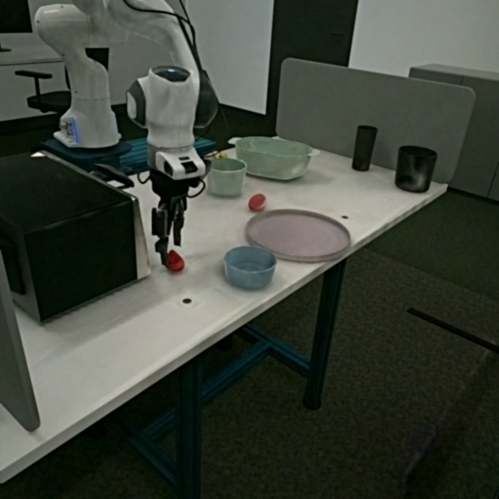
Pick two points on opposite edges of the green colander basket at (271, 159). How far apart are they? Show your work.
Physical span ≈ 24.4 cm
Opposite edges: (235, 152), (309, 164)
Apparent span = √((309 - 235)² + (164 - 152)²) = 75 px
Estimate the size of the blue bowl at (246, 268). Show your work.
Physical span ≈ 10.5 cm
Opposite edges: (225, 267), (275, 267)
Apparent span = 275 - 225 = 50 px
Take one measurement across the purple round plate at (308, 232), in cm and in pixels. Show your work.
Physical span ≈ 27.0 cm
Opposite edges: (246, 230), (351, 241)
Apparent span = √((351 - 246)² + (241 - 230)²) = 106 px
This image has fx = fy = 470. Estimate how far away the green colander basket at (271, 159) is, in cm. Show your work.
Depth = focal length · physical span / apparent span = 470 · 24.4 / 75 = 152.9 cm
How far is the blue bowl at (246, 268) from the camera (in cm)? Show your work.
Depth = focal length · physical span / apparent span = 470 · 10.5 / 50 = 98.7 cm
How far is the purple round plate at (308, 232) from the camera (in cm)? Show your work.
Depth = focal length · physical span / apparent span = 470 · 27.0 / 106 = 119.7 cm
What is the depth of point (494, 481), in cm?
144.9
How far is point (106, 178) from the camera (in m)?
1.448
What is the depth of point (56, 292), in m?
0.818
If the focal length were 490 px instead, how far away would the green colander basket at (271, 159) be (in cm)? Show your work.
Depth = focal length · physical span / apparent span = 490 · 24.4 / 75 = 159.4 cm
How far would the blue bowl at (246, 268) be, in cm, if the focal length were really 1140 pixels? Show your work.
Depth = focal length · physical span / apparent span = 1140 · 10.5 / 50 = 239.4 cm
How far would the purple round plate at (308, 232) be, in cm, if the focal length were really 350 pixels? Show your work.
Depth = focal length · physical span / apparent span = 350 · 27.0 / 106 = 89.2 cm
